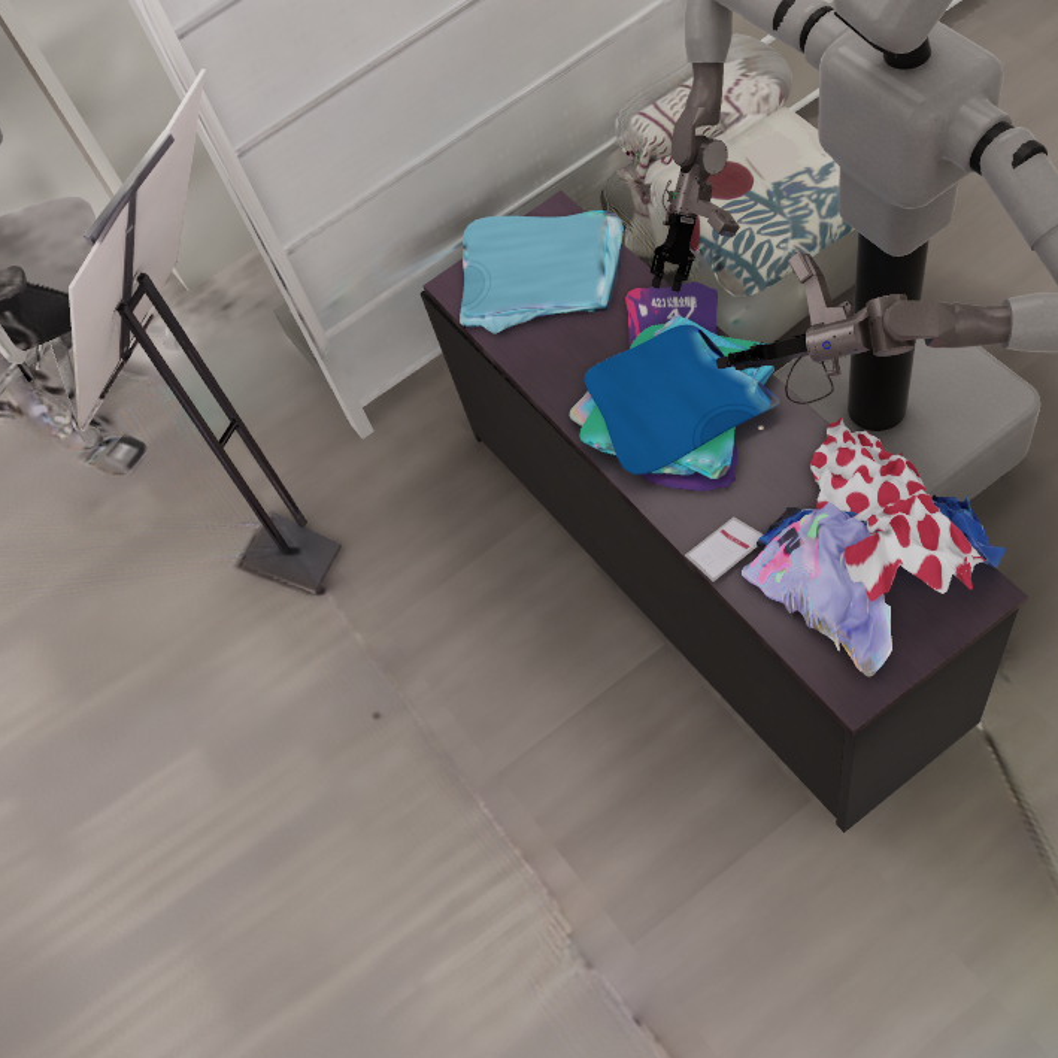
- So which is further, the lavender shirt at 809,555 or the folded pale blue shirt at 564,257? Format: JSON
- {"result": "folded pale blue shirt"}
- Edge to edge, how wide is the folded pale blue shirt at 564,257? In m, please. Format: JSON
- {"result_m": 0.35}
- Guess how far the sign stand at 120,282 is from the lens. In m, please. Format: JSON
- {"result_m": 2.41}
- What depth does the camera see the small white sign at 739,536 at? In m, please. Format: JSON
- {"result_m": 2.38}
